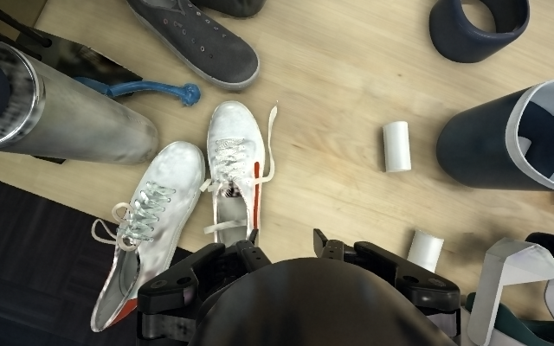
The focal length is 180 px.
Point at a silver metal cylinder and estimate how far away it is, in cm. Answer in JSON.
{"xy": [54, 107], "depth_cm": 15.0}
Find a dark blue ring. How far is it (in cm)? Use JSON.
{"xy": [458, 46], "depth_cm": 30.4}
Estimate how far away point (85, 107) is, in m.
0.175
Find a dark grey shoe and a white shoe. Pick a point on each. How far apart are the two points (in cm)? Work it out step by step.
Dark grey shoe: at (188, 30), depth ≈ 25.2 cm
White shoe: at (170, 195), depth ≈ 24.4 cm
Difference in the image plane ≈ 23.5 cm
Depth difference = 25.2 - 24.4 = 0.8 cm
Total distance = √(difference in the image plane² + depth difference²) = √(23.5² + 0.8²) = 23.5 cm
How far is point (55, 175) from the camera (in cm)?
28.5
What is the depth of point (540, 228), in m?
0.317
